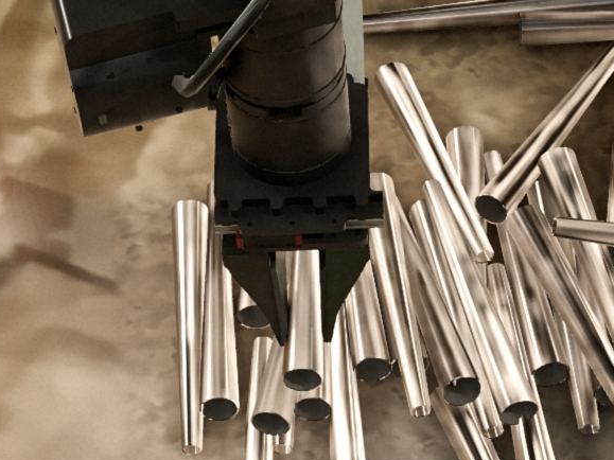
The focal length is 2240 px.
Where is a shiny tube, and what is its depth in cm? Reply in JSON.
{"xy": [533, 249], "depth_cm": 117.6}
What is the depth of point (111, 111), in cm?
98.7
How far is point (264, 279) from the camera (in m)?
1.083
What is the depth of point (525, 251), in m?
1.182
